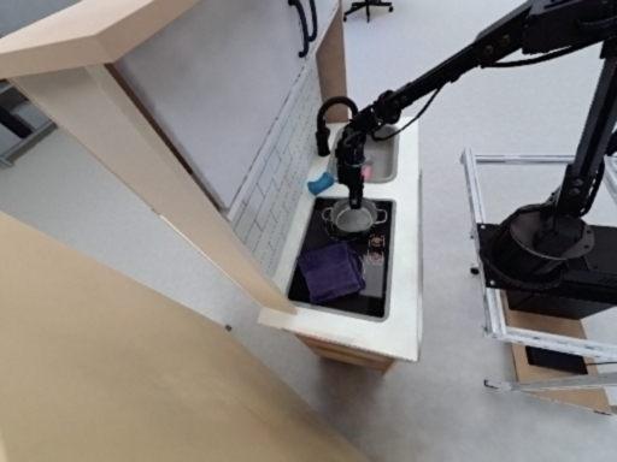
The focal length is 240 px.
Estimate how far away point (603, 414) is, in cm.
77.1
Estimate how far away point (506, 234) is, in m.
0.404
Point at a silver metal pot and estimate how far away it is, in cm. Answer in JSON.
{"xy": [341, 219], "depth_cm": 54.9}
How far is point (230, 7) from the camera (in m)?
0.199
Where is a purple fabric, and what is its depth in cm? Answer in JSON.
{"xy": [341, 273], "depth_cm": 46.3}
